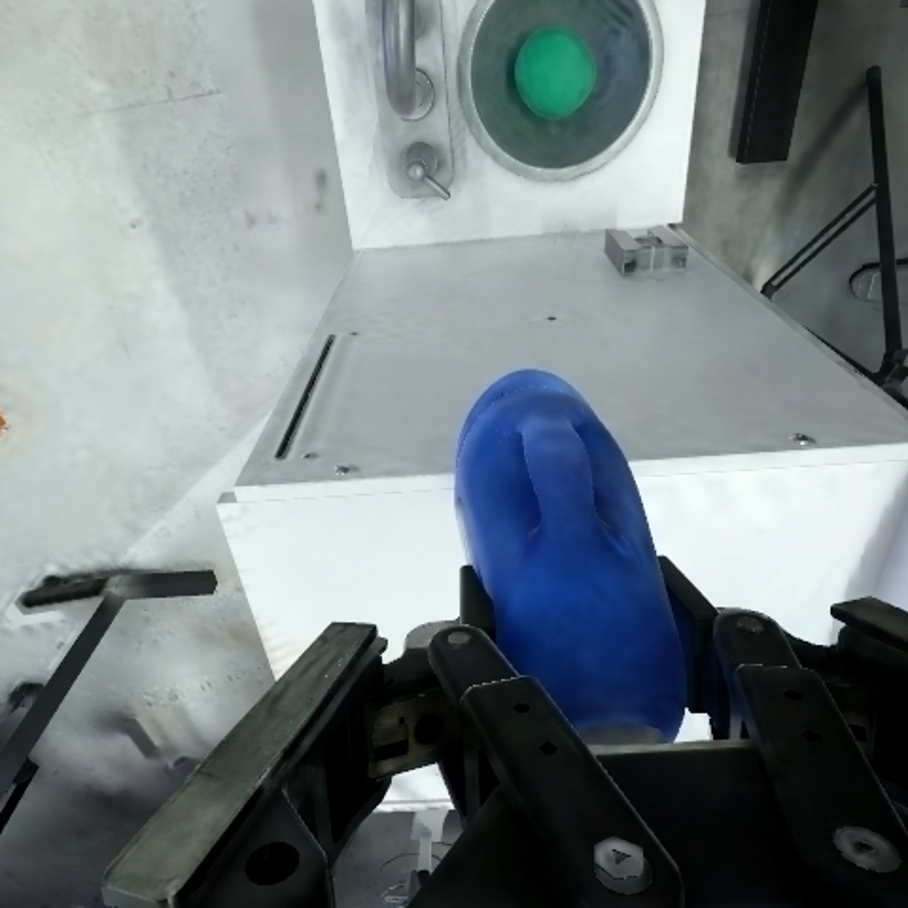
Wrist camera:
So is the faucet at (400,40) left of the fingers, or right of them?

left

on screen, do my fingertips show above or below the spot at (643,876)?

above

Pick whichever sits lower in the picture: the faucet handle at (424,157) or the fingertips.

the fingertips

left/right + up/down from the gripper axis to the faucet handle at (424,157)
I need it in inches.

1.9 inches left and 7.6 inches up

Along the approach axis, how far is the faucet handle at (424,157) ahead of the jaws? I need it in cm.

39.2 centimeters

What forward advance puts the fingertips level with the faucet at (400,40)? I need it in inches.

10.0 inches

